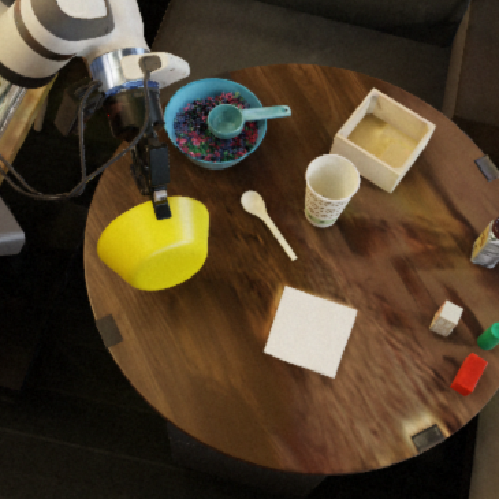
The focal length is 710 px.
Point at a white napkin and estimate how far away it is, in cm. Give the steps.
Pixel: (323, 330)
Edge pixels: (274, 319), (345, 344)
Span in the image = √((345 − 274)² + (344 − 319)²) = 75 px
Actual span ≈ 12.1 cm
Distance from the camera = focal length × actual span / span in the image = 710 × 12.1 / 75 = 114.5 cm
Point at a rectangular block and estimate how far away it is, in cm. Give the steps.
Pixel: (469, 365)
Edge pixels: (459, 392), (478, 357)
Span in the image = √((478 − 459)² + (392 − 357)²) = 40 px
Actual span ≈ 6.4 cm
Distance from the camera = focal length × actual span / span in the image = 710 × 6.4 / 40 = 113.6 cm
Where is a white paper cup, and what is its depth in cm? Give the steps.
Pixel: (326, 174)
Edge pixels: (332, 154), (332, 225)
Span in the image = 225 − 154 = 71 px
Actual span ≈ 12.3 cm
Distance from the camera = focal length × actual span / span in the image = 710 × 12.3 / 71 = 123.0 cm
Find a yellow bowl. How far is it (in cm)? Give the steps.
Pixel: (142, 239)
Edge pixels: (97, 244), (207, 244)
Span in the image = 207 − 97 = 110 px
Actual span ≈ 15.6 cm
Distance from the camera = focal length × actual span / span in the image = 710 × 15.6 / 110 = 100.7 cm
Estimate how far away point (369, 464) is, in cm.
107.2
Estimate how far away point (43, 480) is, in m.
2.007
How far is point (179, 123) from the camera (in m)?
1.217
